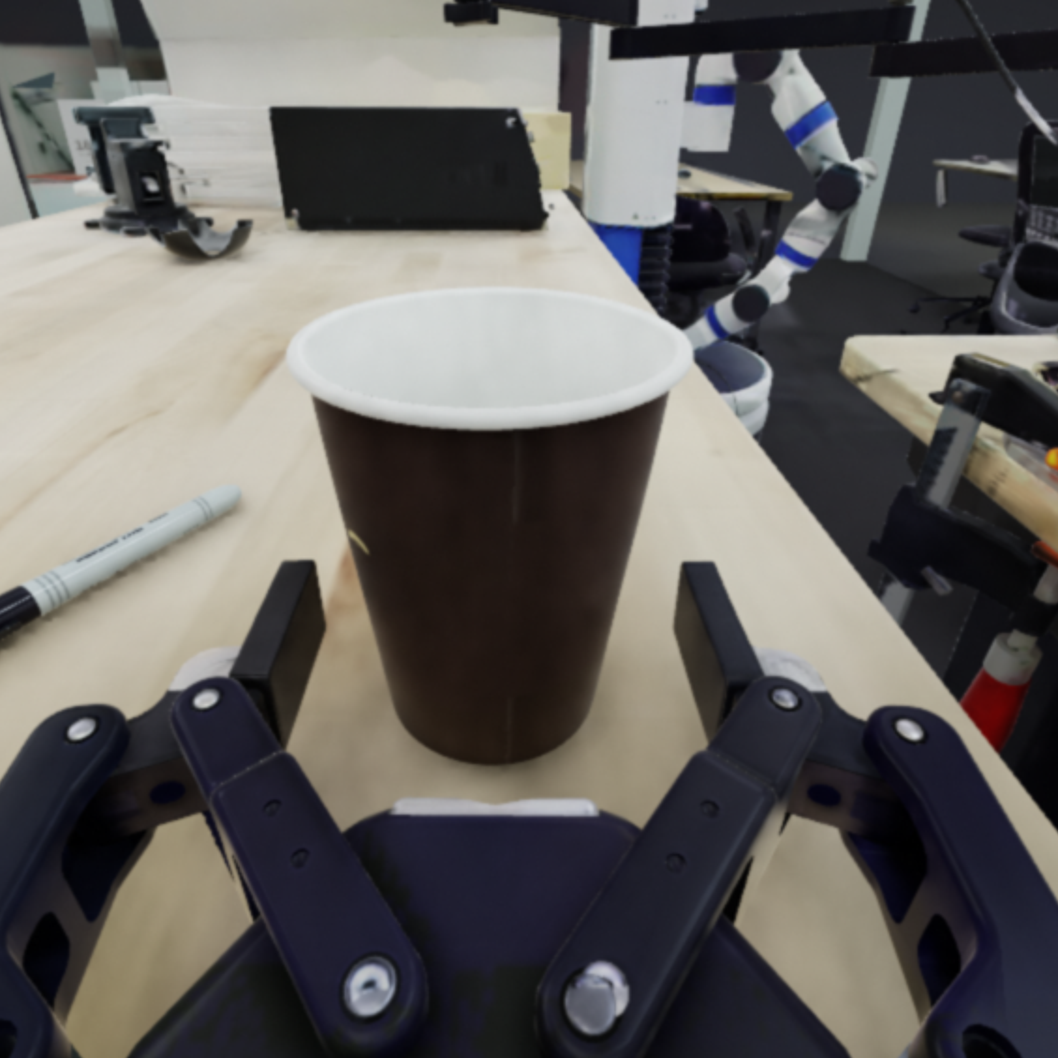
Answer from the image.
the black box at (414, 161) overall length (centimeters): 33
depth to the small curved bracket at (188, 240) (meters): 0.69
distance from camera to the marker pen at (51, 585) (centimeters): 22
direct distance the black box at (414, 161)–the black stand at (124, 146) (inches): 14
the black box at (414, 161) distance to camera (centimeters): 85
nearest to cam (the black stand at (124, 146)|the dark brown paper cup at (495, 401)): dark brown paper cup
